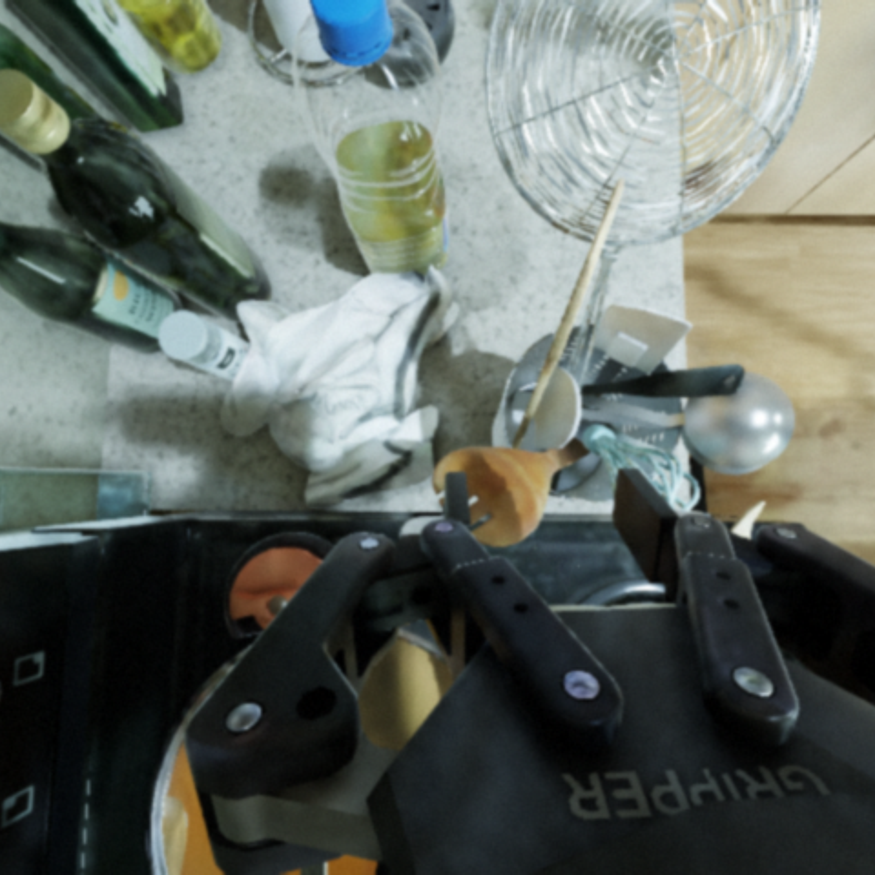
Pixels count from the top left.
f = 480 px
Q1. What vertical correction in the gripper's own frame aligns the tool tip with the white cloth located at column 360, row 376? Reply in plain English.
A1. In the gripper's frame, the vertical correction needed to align with the white cloth located at column 360, row 376 is 2.0 centimetres down.

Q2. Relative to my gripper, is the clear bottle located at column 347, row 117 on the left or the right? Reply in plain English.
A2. In this image, the clear bottle located at column 347, row 117 sits on the gripper's left.

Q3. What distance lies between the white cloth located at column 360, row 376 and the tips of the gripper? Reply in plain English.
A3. The separation between the fingertips and the white cloth measures 31.8 centimetres.

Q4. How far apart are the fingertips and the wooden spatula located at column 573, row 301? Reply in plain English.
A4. The wooden spatula located at column 573, row 301 is located 9.8 centimetres from the end effector's fingertips.

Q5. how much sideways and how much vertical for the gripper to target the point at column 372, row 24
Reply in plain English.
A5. To point right at the point at column 372, row 24, I need to shift 6.8 centimetres left and 19.2 centimetres up.

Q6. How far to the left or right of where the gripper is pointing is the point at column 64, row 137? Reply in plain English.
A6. Relative to the jaws, the side-to-side position of the point at column 64, row 137 is 25.5 centimetres left.

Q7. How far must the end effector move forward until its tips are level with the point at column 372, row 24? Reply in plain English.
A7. The remaining forward travel before the fingers are even with the point at column 372, row 24 is 14.8 centimetres.

